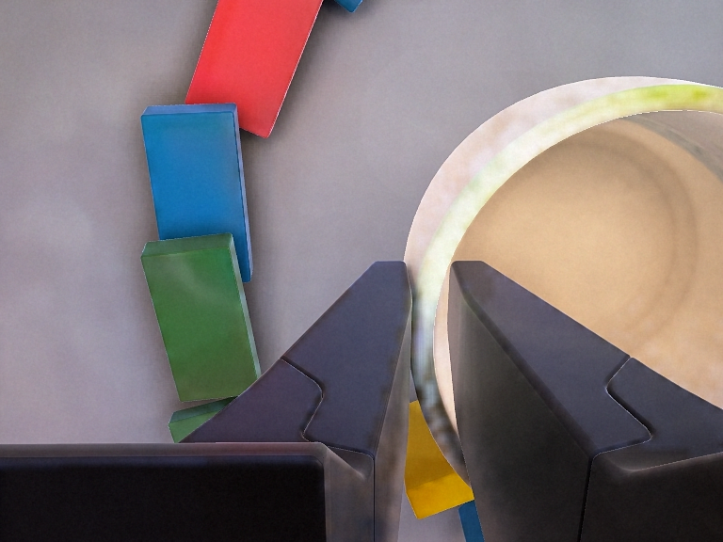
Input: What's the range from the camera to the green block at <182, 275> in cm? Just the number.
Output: 20.3
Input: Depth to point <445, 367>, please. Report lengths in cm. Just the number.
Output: 12.4
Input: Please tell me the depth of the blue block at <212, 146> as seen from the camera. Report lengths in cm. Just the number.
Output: 19.7
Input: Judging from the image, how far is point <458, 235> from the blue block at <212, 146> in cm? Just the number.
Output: 11.4
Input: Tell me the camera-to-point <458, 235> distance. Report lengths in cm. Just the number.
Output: 9.6
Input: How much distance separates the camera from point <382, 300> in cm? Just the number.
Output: 9.3
